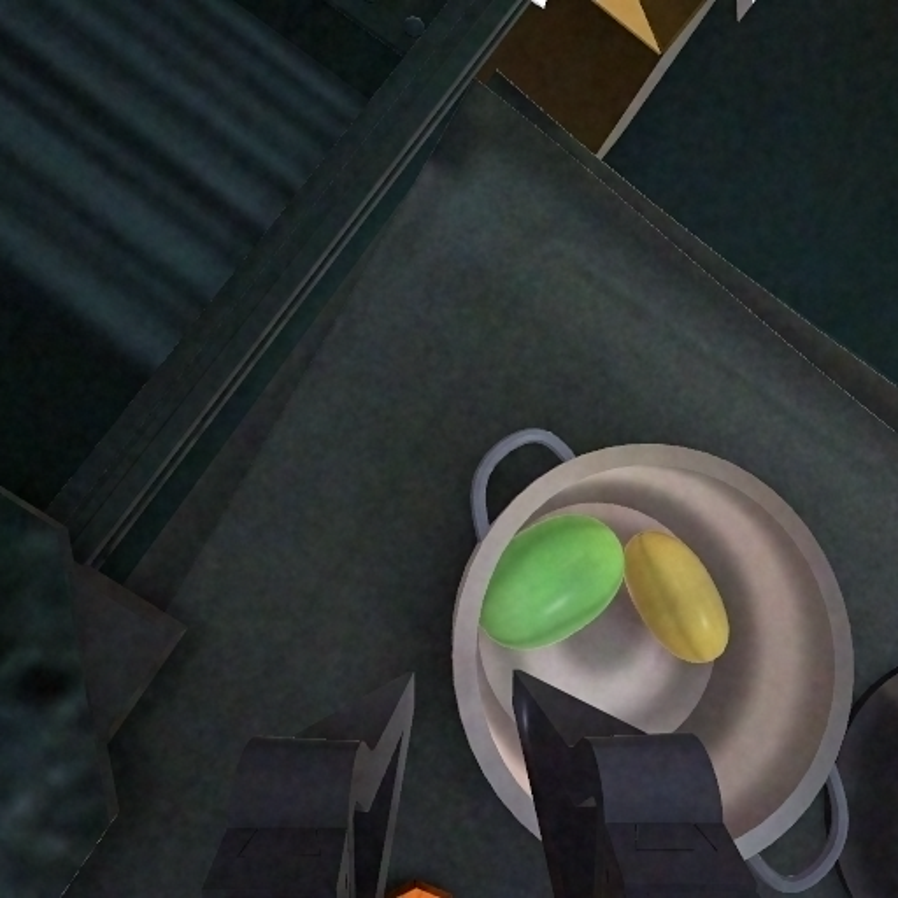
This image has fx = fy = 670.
The vertical component of the yellow toy food's offset from the gripper axis, in the wrist image, is 0.01 m up.
The vertical component of the spot at (867, 786)'s offset from the gripper axis, in the wrist image, is 0.07 m down.
The vertical component of the spot at (865, 791)'s offset from the gripper axis, in the wrist image, is 0.07 m down.
